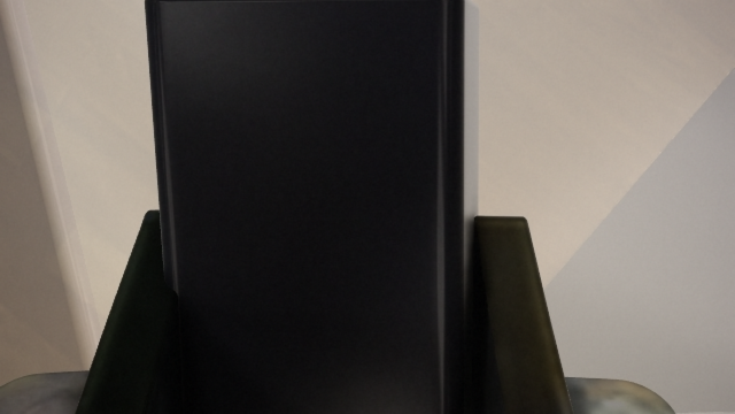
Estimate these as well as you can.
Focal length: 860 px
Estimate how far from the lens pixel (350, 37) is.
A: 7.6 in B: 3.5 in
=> B
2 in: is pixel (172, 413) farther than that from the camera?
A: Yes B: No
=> A
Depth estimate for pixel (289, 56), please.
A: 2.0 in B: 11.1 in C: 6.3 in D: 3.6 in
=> D
